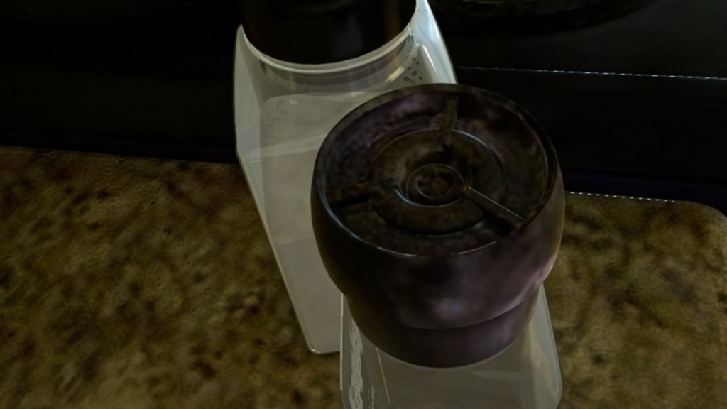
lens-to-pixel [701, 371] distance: 11 inches
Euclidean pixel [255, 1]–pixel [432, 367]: 4 inches
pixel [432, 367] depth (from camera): 6 inches
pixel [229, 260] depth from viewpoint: 14 inches
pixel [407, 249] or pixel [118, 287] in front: Pixel [407, 249]
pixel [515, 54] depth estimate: 14 inches
